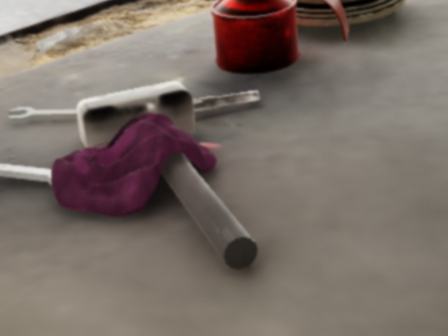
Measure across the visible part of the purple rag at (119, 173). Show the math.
Physical size: about 12.1 cm
Opposite edges: (61, 205), (190, 135)
Size in the image = sqrt((190 - 61)^2 + (205 - 135)^2) = 147 px
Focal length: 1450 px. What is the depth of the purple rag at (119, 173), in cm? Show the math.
Distance = focal length * physical size / size in the image = 1450 * 12.1 / 147 = 119.4 cm
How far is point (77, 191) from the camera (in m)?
1.174
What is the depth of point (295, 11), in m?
1.438
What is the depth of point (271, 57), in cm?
141.8
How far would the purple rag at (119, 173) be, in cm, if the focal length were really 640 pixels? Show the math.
Distance = focal length * physical size / size in the image = 640 * 12.1 / 147 = 52.7 cm
